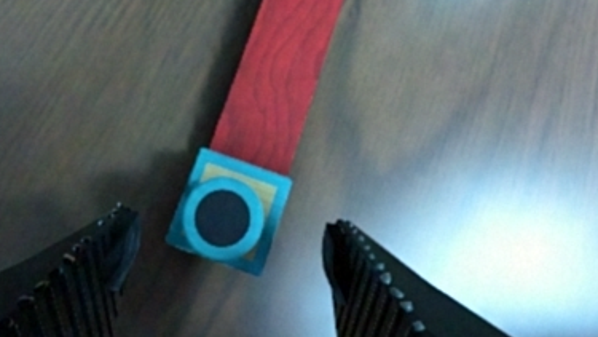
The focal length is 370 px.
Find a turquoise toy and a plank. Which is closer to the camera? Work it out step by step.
Turquoise toy: at (232, 214), depth ~ 8.4 cm
Plank: at (284, 90), depth ~ 13.8 cm
Comparison: 8.4 < 13.8
Closer to the camera: turquoise toy
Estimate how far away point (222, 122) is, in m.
0.14
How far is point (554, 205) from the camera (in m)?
0.15
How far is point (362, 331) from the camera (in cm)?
6.6
